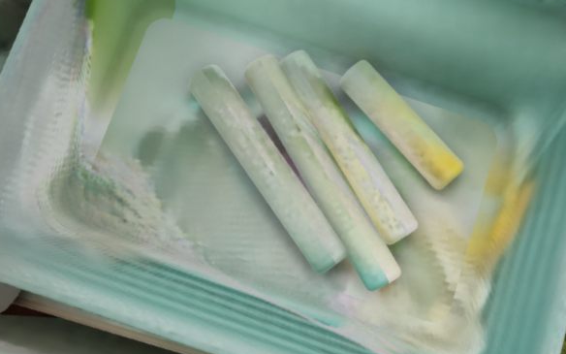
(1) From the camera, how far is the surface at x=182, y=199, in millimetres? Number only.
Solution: 466
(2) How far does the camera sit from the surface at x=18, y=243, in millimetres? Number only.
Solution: 403
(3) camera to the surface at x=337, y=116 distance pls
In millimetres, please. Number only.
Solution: 454
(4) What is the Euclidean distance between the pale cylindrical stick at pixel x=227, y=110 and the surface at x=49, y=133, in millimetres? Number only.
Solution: 105
